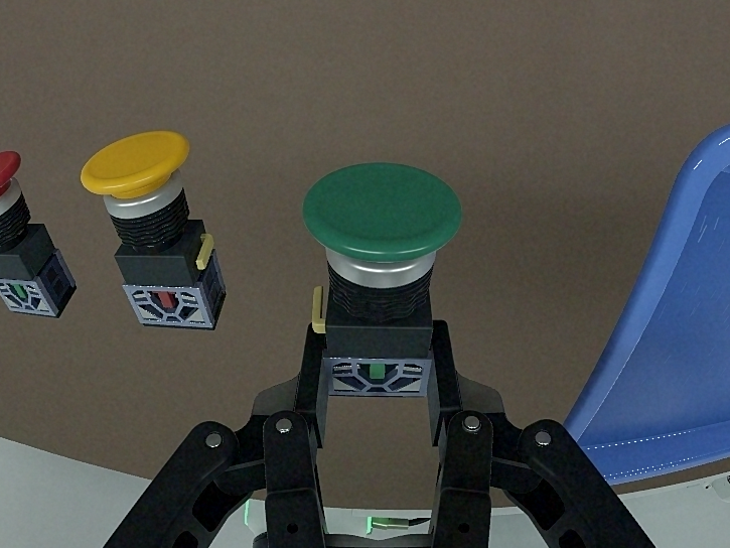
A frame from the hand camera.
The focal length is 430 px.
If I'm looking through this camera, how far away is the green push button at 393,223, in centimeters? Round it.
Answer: About 10 centimeters.
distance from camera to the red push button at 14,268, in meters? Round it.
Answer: About 0.15 meters.
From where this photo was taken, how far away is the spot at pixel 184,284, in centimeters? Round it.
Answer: About 15 centimeters.
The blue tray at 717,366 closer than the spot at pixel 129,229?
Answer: Nope.
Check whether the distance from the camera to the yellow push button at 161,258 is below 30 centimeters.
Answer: Yep.
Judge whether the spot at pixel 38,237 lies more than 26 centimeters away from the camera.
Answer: Nope.
